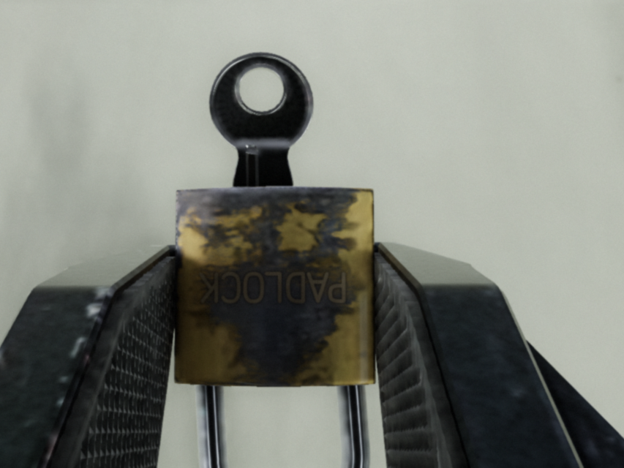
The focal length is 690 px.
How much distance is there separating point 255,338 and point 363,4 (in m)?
0.099

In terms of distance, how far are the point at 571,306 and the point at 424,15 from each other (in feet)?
0.241

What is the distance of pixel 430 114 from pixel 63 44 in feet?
0.258

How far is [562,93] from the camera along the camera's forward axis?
0.167 meters

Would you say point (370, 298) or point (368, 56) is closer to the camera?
point (370, 298)

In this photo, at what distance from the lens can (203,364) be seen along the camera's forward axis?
3.24 inches

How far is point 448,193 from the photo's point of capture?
15.3cm

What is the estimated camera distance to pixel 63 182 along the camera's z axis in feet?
0.425

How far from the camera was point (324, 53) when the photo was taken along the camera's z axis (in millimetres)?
150

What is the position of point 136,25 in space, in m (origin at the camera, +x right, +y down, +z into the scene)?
(-0.035, -0.042, 0.139)

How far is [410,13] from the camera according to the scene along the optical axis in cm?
15.8

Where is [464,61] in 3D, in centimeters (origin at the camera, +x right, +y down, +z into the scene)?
(3.5, -3.9, 16.0)

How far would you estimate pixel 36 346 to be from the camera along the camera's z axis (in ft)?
0.171

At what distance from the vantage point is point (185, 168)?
5.39 inches

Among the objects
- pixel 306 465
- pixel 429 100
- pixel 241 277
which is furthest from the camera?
pixel 429 100

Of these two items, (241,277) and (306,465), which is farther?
(306,465)
